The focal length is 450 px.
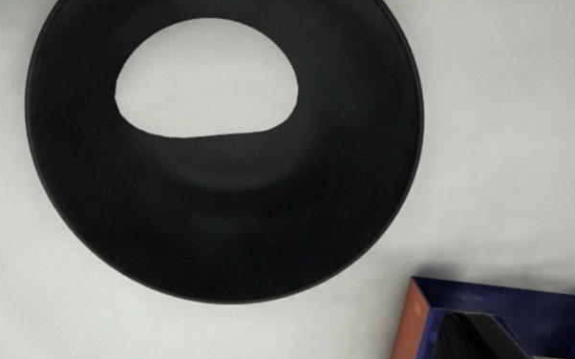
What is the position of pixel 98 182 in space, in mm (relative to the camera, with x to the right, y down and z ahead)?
(-101, 2, 229)

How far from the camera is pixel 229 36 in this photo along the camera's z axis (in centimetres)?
23.2

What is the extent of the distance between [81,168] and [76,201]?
0.74 inches

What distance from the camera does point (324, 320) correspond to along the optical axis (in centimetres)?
30.3

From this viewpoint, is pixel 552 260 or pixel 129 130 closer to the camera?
pixel 129 130

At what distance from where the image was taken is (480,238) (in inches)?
11.39

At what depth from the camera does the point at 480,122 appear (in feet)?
0.868

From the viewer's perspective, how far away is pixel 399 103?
208 mm

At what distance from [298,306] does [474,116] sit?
0.507 ft

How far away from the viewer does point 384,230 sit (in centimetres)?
21.1

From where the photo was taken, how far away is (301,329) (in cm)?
30.5

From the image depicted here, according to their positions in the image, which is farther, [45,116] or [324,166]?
[324,166]

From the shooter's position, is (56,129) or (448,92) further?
(448,92)

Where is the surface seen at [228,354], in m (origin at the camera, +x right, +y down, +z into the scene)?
(-0.042, 0.119, 0.309)

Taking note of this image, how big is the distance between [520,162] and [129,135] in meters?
0.220

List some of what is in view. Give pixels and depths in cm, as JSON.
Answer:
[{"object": "black bowl", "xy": [222, 212], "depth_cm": 26.1}]

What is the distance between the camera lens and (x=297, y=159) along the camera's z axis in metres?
0.258

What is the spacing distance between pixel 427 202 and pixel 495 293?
0.075 metres
